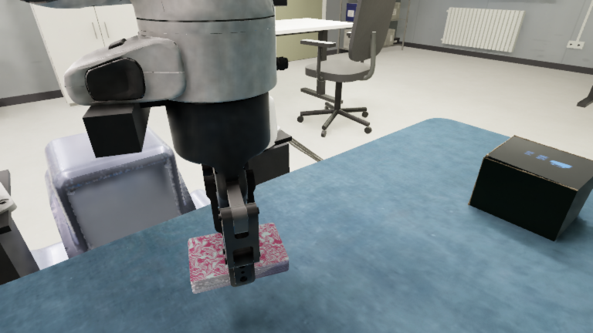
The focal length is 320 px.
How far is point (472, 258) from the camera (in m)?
0.41
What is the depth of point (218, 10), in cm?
17.6
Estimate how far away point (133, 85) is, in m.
0.19
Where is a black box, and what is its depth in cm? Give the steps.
Pixel: (518, 196)
Endpoints: (515, 225), (549, 146)
Span in pixels = √((549 - 515)² + (225 - 146)²) = 86 px
Physical span ≈ 13.2 cm
Depth = focal length × physical span / span in pixels = 320 × 13.2 / 86 = 49.1 cm
